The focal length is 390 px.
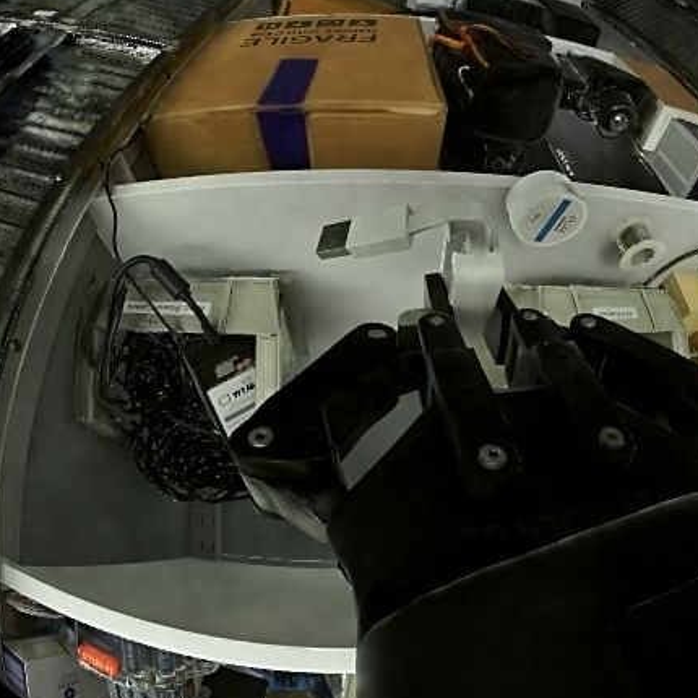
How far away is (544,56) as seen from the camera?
0.368 m

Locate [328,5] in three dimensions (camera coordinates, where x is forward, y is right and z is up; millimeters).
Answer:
(560, -72, 675)

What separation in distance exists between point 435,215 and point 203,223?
27.7 cm

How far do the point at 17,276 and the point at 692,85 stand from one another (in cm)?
92.5

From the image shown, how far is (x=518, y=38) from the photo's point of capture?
391mm

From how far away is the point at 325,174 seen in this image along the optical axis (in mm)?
282

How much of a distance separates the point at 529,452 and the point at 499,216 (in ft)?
0.942

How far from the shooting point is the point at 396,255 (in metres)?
0.361

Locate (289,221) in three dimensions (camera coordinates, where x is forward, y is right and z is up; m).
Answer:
(0.320, -0.053, 0.108)

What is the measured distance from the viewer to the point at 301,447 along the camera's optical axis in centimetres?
8.2

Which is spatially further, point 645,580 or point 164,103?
point 164,103

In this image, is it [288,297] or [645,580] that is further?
[288,297]

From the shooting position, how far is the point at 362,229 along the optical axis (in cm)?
11.5

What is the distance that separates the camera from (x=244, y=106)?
32.7 centimetres

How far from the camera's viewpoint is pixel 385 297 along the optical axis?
1.412 ft

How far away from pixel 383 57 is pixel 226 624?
1.849ft

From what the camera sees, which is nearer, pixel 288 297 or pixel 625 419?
pixel 625 419

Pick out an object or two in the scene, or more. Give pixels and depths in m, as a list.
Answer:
- black bag (499, 78): 0.341 m
